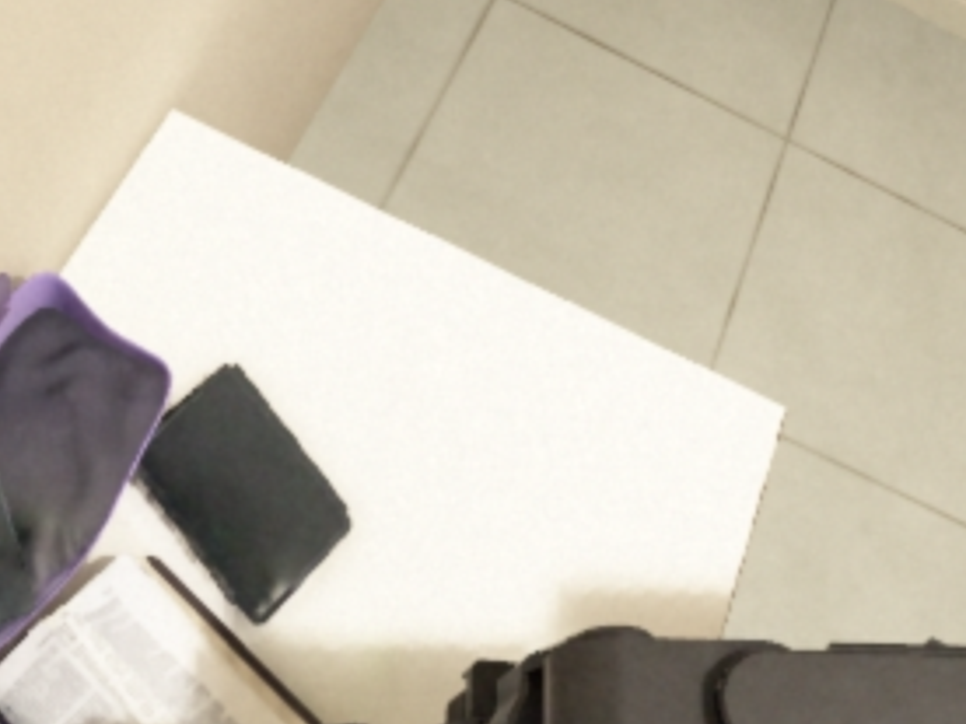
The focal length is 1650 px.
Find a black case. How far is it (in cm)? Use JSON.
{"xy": [260, 515], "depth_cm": 95.7}
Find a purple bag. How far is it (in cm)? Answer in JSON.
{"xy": [12, 386], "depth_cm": 88.9}
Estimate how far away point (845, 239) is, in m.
2.27
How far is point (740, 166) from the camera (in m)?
2.27
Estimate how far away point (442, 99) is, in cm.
213.3
